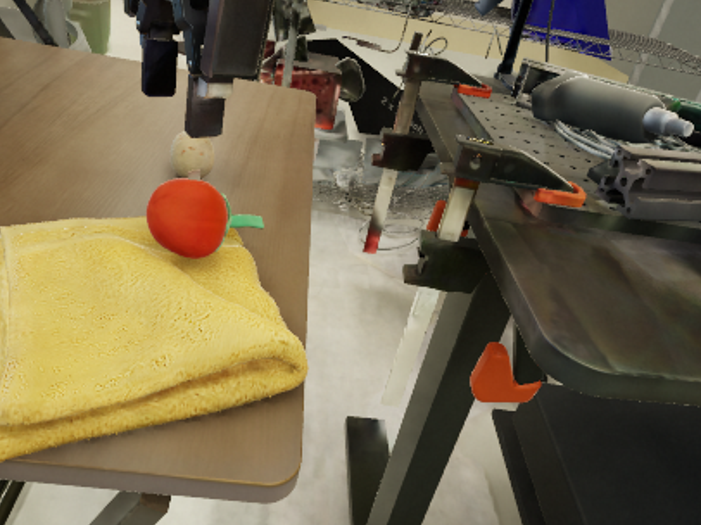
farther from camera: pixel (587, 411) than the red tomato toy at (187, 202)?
yes
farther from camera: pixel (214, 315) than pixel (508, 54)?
no
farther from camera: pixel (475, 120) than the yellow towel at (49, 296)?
yes
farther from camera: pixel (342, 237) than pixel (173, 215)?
yes
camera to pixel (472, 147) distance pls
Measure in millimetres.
around 400 mm
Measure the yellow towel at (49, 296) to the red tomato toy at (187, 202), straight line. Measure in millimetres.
around 94 mm
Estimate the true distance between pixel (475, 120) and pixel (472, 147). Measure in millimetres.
around 187 mm
